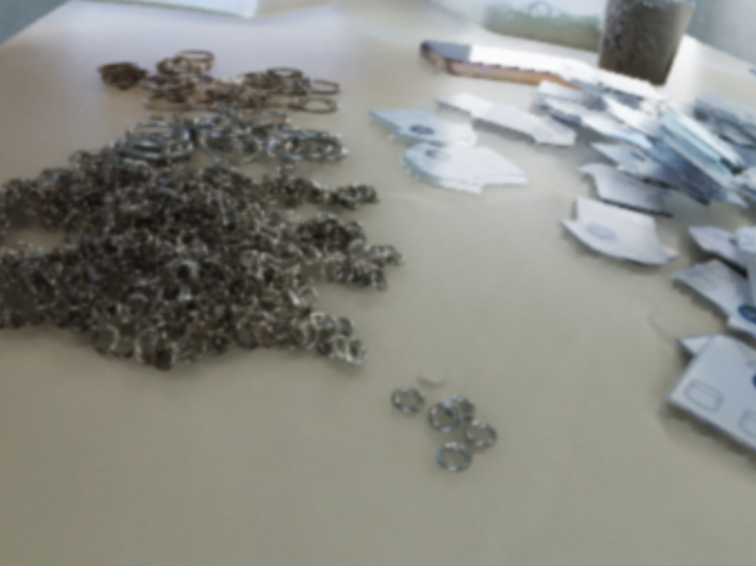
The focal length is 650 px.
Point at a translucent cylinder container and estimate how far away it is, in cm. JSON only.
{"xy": [665, 1], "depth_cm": 50.9}
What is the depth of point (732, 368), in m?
0.172
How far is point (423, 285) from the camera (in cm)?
19.3
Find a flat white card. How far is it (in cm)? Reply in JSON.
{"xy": [555, 135], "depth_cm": 33.5}
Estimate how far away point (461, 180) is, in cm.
26.0
